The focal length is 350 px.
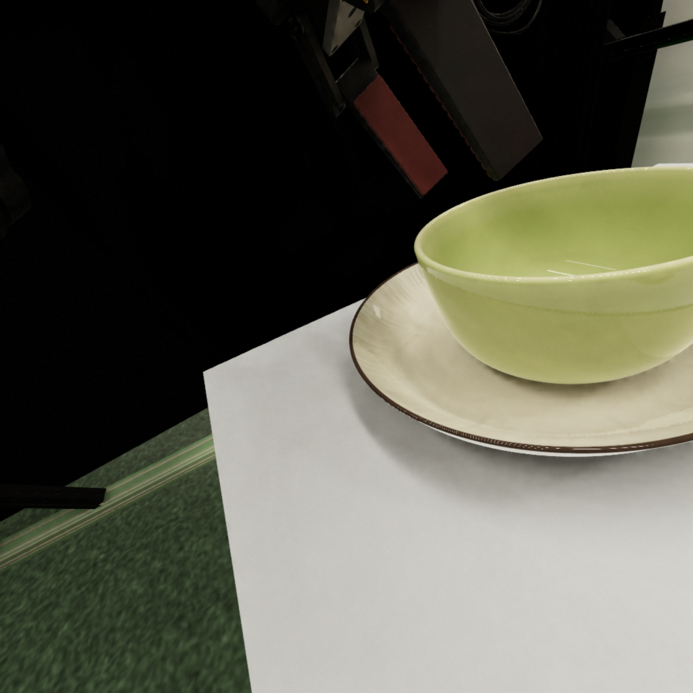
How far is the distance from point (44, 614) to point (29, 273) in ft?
2.582

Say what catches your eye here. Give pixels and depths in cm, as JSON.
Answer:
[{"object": "green ceramic bowl", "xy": [532, 315], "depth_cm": 11.3}]

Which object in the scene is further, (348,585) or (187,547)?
(187,547)

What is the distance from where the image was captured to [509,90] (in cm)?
13.2

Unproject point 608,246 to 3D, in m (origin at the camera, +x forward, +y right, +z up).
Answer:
(0.181, 0.137, 0.053)

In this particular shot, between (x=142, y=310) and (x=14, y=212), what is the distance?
762 mm

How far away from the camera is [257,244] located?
1057 mm

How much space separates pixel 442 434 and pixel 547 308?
76 mm

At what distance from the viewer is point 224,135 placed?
87.9 centimetres

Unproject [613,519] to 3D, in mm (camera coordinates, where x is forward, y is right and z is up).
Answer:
(114, 88, -57)

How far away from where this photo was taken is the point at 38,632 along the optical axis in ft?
2.481

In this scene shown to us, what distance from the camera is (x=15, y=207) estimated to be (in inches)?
11.37

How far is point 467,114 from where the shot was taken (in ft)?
0.433

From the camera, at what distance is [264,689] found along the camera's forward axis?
103 mm

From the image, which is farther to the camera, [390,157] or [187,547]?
[187,547]

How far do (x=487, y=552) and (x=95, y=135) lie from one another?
1.036m

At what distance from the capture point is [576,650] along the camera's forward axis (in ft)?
0.302

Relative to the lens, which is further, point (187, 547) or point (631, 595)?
point (187, 547)
